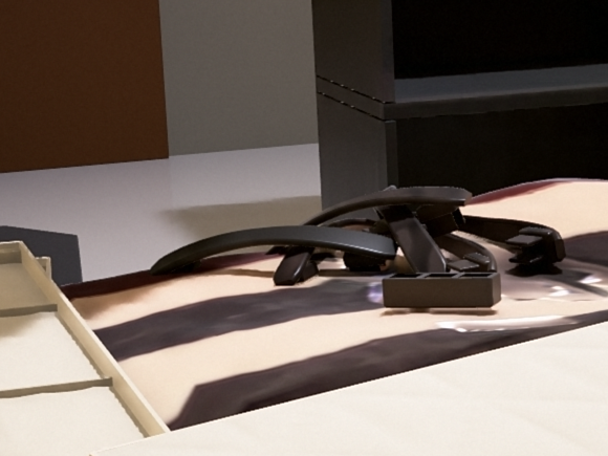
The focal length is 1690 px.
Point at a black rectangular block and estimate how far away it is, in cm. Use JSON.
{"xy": [490, 284], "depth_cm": 63.4}
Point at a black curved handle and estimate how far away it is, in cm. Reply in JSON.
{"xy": [185, 261], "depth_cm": 75.9}
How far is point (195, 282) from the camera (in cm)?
74.2
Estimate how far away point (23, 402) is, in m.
0.577
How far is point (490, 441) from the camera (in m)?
0.475
